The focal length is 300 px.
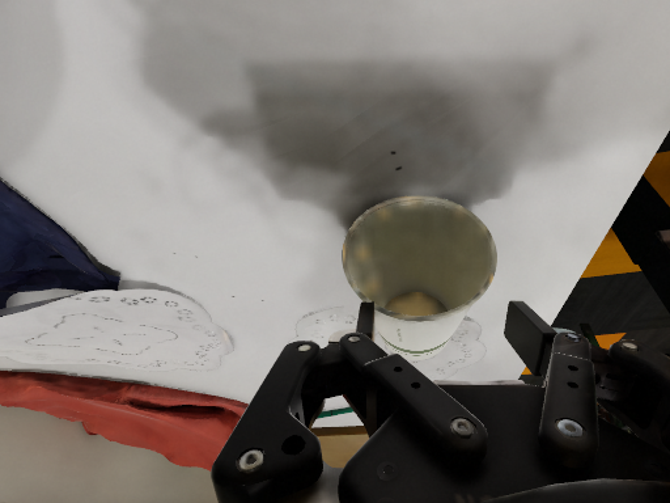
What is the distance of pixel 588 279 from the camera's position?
1.234 m

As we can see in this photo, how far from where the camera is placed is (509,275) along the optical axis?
0.788ft

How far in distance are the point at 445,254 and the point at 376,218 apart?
6.1 cm

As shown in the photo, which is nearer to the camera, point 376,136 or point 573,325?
point 376,136

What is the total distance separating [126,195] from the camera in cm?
22.8

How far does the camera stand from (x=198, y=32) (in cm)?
15.7

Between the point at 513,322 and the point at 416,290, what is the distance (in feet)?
0.414

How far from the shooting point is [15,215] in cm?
23.8

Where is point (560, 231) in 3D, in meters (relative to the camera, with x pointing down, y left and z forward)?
(-0.013, -0.167, 0.201)

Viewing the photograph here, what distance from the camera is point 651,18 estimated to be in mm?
123

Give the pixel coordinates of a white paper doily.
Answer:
(20, 326)

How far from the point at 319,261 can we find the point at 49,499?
2.291 feet

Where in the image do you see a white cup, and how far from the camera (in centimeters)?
(402, 266), 24.2 centimeters

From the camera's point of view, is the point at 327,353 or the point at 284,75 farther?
the point at 284,75

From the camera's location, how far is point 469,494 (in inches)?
2.08

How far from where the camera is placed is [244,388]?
0.493 m

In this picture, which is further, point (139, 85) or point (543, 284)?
point (543, 284)

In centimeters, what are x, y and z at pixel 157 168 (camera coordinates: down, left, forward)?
(-4.4, 10.0, 20.9)

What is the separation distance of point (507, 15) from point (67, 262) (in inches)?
12.97

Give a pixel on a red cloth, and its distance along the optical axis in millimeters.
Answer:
(135, 409), 461 millimeters
